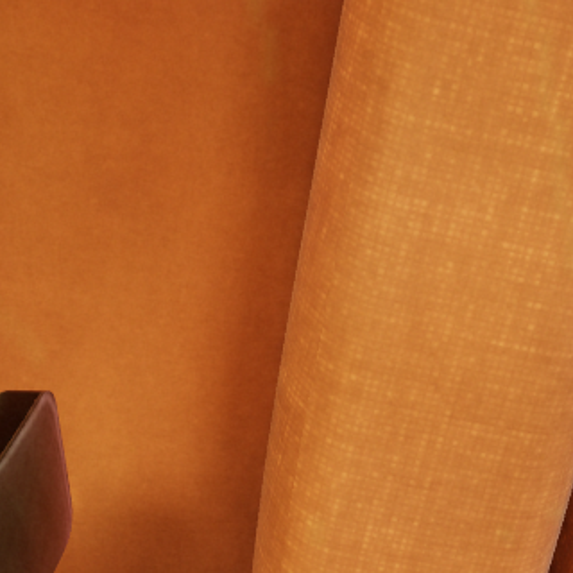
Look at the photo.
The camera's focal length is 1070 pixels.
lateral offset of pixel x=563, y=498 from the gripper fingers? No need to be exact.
4 centimetres right
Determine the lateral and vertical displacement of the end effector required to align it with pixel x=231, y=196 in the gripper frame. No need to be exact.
8 centimetres left / 7 centimetres down
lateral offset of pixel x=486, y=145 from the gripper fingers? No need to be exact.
2 centimetres right
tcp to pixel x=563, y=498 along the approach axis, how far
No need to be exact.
12 centimetres
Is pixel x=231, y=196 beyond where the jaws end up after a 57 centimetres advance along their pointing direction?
no
